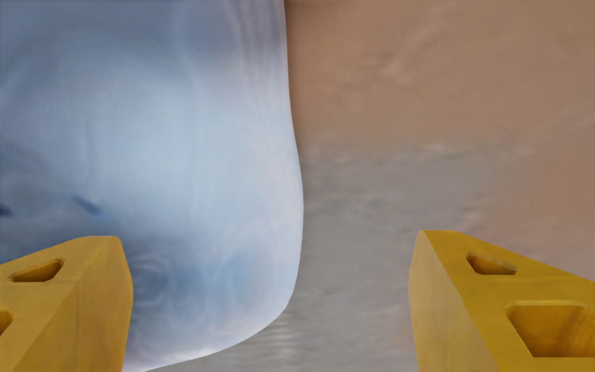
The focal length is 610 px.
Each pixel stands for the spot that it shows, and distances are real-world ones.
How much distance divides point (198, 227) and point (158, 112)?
0.035m

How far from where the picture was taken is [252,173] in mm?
137

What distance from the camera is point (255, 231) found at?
0.485ft

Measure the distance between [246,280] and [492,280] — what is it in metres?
0.090

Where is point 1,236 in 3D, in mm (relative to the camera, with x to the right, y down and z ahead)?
(-64, 11, 133)

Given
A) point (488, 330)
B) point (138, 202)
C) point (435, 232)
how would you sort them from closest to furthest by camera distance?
point (488, 330) → point (435, 232) → point (138, 202)

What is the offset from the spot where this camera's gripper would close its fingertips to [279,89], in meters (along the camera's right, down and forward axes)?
(0.000, -0.032, 0.031)

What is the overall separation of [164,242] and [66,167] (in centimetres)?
3.1

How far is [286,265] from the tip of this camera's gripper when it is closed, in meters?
0.059

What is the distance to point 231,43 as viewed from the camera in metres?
0.115

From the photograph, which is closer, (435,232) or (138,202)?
(435,232)

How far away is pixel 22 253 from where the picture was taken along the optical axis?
13.9 cm

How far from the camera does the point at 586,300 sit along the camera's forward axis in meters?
0.070

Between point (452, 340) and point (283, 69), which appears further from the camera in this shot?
point (283, 69)

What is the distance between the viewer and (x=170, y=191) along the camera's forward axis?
140mm

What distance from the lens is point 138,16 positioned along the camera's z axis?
0.110m

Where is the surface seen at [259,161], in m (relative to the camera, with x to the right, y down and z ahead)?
(-0.008, -0.005, 0.135)

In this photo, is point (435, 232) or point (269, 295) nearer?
point (435, 232)

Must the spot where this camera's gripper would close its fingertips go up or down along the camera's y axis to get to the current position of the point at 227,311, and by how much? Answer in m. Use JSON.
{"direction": "down", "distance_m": 0.020}

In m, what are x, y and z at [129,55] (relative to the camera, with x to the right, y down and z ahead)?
(-0.031, -0.024, 0.115)

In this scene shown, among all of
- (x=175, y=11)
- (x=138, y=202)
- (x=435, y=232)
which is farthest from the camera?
(x=138, y=202)

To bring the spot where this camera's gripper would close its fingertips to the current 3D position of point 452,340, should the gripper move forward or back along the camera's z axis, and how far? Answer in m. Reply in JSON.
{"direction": "back", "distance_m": 0.021}

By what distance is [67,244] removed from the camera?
0.084m

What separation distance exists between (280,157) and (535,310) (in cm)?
7.5

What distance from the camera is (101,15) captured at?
0.108m
